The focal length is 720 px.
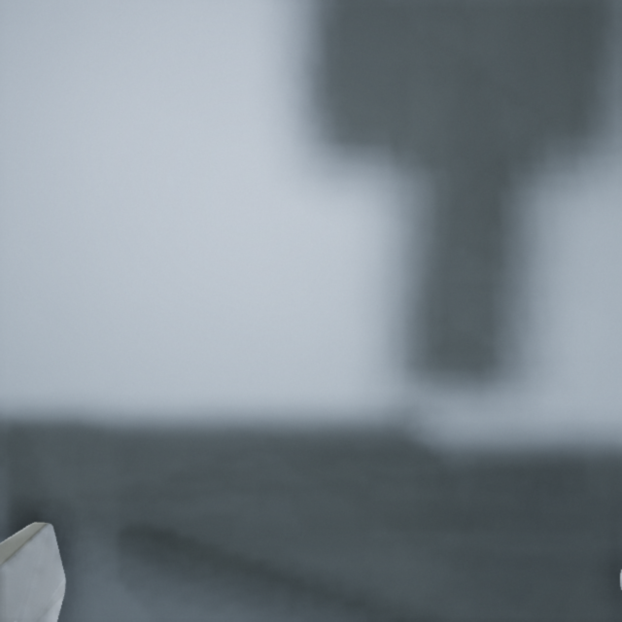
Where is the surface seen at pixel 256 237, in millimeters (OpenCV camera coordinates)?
(-8, -11, 109)

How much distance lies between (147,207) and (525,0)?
0.200ft

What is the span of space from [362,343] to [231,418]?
25 millimetres

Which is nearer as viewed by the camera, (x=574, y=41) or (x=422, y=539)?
(x=574, y=41)

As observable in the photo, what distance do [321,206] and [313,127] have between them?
0.011 metres

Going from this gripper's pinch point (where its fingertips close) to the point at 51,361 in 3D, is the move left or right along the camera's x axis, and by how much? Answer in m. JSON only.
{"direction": "left", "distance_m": 0.046}

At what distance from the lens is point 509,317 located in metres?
0.112

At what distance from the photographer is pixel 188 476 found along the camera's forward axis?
0.121m

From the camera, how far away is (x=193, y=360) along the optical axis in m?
0.115

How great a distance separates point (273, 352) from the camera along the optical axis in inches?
4.51

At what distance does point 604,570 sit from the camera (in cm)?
12.5

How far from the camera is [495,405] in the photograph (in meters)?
0.116

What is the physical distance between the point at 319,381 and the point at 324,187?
3.1 centimetres

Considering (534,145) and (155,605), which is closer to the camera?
(534,145)

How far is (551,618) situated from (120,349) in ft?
0.291

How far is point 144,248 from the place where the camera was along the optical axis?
0.361 ft

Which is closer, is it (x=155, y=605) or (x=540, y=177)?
(x=540, y=177)

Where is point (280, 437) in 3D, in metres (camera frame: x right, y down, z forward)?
(-0.005, 0.021, 0.119)

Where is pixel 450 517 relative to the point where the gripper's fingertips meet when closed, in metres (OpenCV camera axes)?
(0.020, -0.002, 0.009)

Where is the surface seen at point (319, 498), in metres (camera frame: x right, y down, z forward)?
(0.001, 0.032, 0.122)

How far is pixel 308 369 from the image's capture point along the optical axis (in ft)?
0.378

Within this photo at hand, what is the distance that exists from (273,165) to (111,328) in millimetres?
36

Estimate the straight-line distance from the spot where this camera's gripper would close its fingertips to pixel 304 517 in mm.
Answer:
11

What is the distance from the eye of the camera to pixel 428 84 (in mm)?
102
